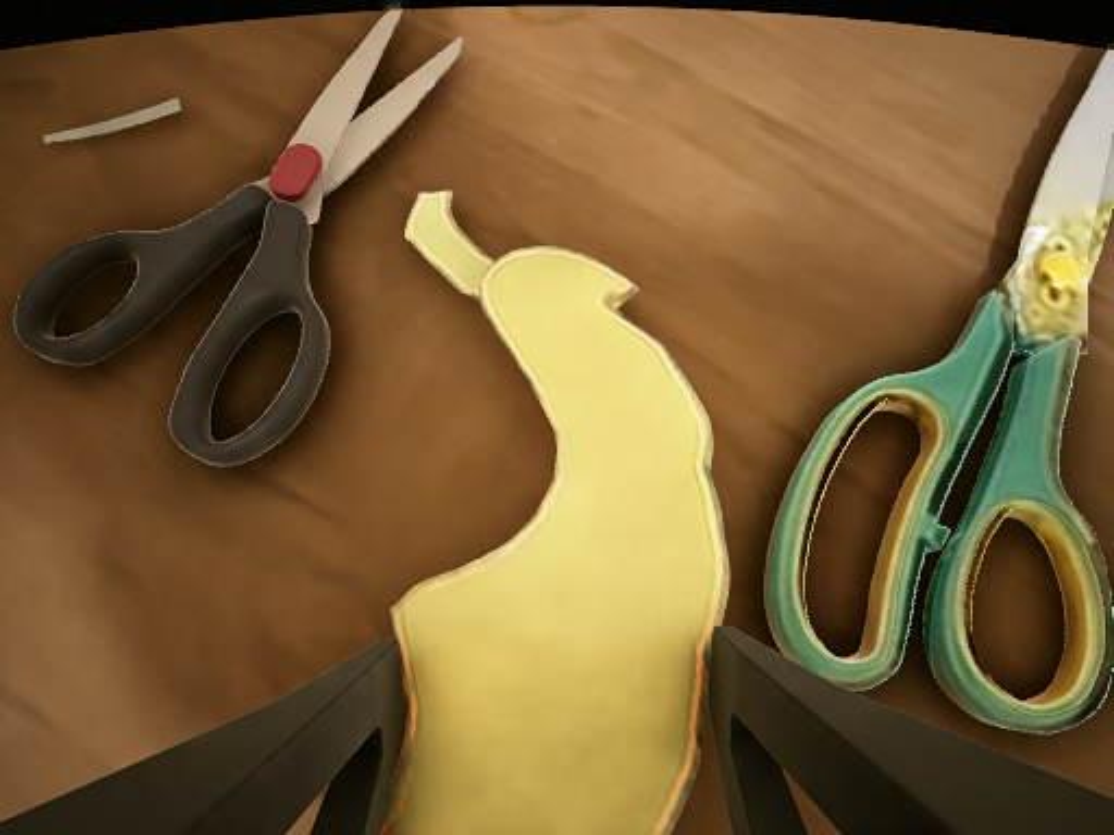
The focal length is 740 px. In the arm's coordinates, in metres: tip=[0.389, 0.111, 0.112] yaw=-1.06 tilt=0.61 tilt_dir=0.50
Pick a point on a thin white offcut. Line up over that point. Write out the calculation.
Thin white offcut: pixel (98, 129)
Where the gripper would land: (553, 662)
Error right in the picture ≈ -0.121 m
Error up in the picture ≈ 0.134 m
Picture right, in the arm's axes = (cos(yaw), sin(yaw)) = (cos(-1.06), sin(-1.06)) = (0.489, -0.872)
Picture up, in the arm's axes = (-sin(yaw), cos(yaw)) = (0.872, 0.489)
Move = error right * picture right + error up * picture up = -0.121 * (0.489, -0.872) + 0.134 * (0.872, 0.489) = (0.058, 0.171) m
New position = tip + move = (0.389, 0.111) + (0.058, 0.171) = (0.447, 0.282) m
Distance to move = sqrt(0.058^2 + 0.171^2) = 0.181 m
Lined up before the move (within 0.02 m)? 0.181 >= 0.02, so no
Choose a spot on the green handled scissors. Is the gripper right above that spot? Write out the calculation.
Green handled scissors: pixel (1038, 309)
Where the gripper would land: (553, 662)
Error right in the picture ≈ 0.116 m
Error up in the picture ≈ 0.080 m
Picture right, in the arm's axes = (cos(yaw), sin(yaw)) = (cos(-1.06), sin(-1.06)) = (0.489, -0.872)
Picture up, in the arm's axes = (-sin(yaw), cos(yaw)) = (0.872, 0.489)
Move = error right * picture right + error up * picture up = 0.116 * (0.489, -0.872) + 0.080 * (0.872, 0.489) = (0.126, -0.062) m
New position = tip + move = (0.389, 0.111) + (0.126, -0.062) = (0.515, 0.049) m
Distance to move = sqrt(0.126^2 + (-0.062)^2) = 0.140 m
Lined up (within 0.02 m)? 0.140 >= 0.02, so no
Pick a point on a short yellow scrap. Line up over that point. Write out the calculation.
Short yellow scrap: pixel (453, 255)
Where the gripper would land: (553, 662)
Error right in the picture ≈ -0.025 m
Error up in the picture ≈ 0.097 m
Picture right, in the arm's axes = (cos(yaw), sin(yaw)) = (cos(-1.06), sin(-1.06)) = (0.489, -0.872)
Picture up, in the arm's axes = (-sin(yaw), cos(yaw)) = (0.872, 0.489)
Move = error right * picture right + error up * picture up = -0.025 * (0.489, -0.872) + 0.097 * (0.872, 0.489) = (0.072, 0.069) m
New position = tip + move = (0.389, 0.111) + (0.072, 0.069) = (0.461, 0.180) m
Distance to move = sqrt(0.072^2 + 0.069^2) = 0.100 m
Lined up before the move (within 0.02 m)? 0.100 >= 0.02, so no
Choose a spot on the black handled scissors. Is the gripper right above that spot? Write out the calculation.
Black handled scissors: pixel (314, 170)
Where the gripper would land: (553, 662)
Error right in the picture ≈ -0.059 m
Error up in the picture ≈ 0.116 m
Picture right, in the arm's axes = (cos(yaw), sin(yaw)) = (cos(-1.06), sin(-1.06)) = (0.489, -0.872)
Picture up, in the arm's axes = (-sin(yaw), cos(yaw)) = (0.872, 0.489)
Move = error right * picture right + error up * picture up = -0.059 * (0.489, -0.872) + 0.116 * (0.872, 0.489) = (0.072, 0.108) m
New position = tip + move = (0.389, 0.111) + (0.072, 0.108) = (0.461, 0.219) m
Distance to move = sqrt(0.072^2 + 0.108^2) = 0.130 m
Lined up (within 0.02 m)? 0.130 >= 0.02, so no
